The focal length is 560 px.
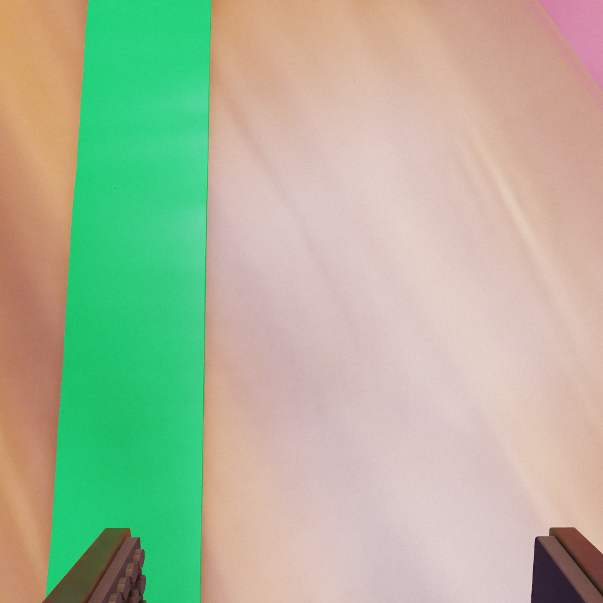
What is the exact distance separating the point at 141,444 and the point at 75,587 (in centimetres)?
11.3

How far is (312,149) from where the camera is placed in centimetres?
21.7

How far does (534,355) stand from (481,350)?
0.061ft

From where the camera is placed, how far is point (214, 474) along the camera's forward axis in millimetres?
191

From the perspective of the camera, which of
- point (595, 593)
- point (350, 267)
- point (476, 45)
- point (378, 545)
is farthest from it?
point (476, 45)

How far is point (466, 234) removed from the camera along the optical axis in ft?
0.68

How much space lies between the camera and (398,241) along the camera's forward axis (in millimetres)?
208

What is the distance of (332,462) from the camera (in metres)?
0.19

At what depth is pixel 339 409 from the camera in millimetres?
195

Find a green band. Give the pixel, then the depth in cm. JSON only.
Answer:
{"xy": [146, 388], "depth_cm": 19.5}

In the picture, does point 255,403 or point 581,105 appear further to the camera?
point 581,105

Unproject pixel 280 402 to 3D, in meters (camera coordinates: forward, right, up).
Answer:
(0.196, -0.007, -0.036)

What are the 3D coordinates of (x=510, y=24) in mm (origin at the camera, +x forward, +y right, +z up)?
(229, 85, 112)

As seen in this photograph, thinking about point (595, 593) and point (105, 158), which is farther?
point (105, 158)

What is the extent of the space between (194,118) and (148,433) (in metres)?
0.12

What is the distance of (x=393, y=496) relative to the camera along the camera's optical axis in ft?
0.62

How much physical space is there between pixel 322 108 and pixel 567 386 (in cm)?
13.9

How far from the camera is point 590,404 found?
0.19m
